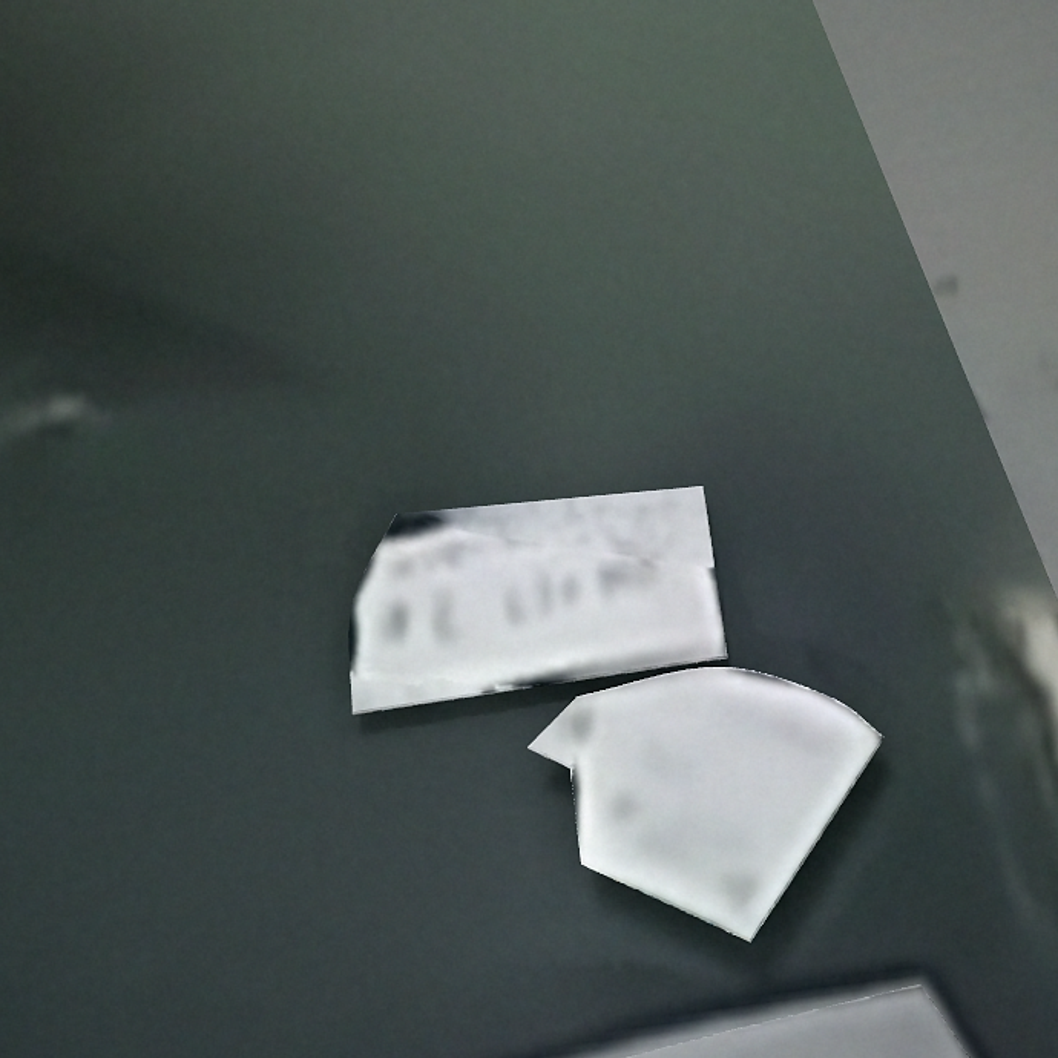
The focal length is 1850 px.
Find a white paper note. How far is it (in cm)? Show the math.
Location: (535, 612)
Edge pixels: (349, 618), (714, 566)
Size in pixels = √((714 − 349)² + (618 − 566)²) = 369 px
True size ≈ 6.3 cm
Depth = focal length × true size ÷ size in pixels = 1850 × 6.3 ÷ 369 = 31.6 cm
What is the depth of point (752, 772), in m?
0.29
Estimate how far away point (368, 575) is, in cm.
32.0
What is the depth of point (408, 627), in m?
0.31
